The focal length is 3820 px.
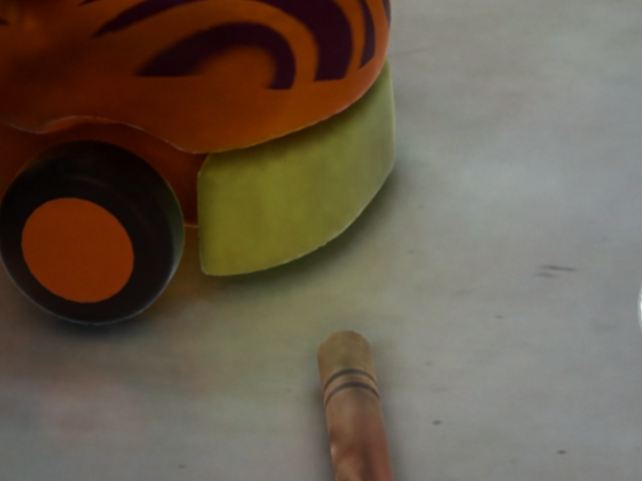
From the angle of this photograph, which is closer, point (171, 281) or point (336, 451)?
point (336, 451)

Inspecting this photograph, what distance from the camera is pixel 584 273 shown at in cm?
61.4

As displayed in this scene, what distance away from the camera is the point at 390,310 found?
604mm

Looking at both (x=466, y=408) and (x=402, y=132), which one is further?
(x=402, y=132)

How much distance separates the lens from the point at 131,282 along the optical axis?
1.944 ft

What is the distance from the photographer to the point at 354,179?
0.619m

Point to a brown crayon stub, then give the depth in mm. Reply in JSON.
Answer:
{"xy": [364, 442], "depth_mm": 551}

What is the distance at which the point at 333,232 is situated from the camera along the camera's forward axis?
0.617 metres

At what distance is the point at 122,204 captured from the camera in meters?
0.587

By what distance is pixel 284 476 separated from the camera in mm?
560

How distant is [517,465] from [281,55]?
7.8 cm

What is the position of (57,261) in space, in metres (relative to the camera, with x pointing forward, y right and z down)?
(0.594, -0.041, 0.003)

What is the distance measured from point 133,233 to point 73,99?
0.94 inches

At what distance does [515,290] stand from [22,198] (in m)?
0.080

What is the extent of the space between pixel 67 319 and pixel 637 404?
9.1 centimetres

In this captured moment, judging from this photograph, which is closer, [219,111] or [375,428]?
[375,428]

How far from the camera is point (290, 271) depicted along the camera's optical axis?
0.617 m

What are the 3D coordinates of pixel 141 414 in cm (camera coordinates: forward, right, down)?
(57.7, -2.7, 2.6)
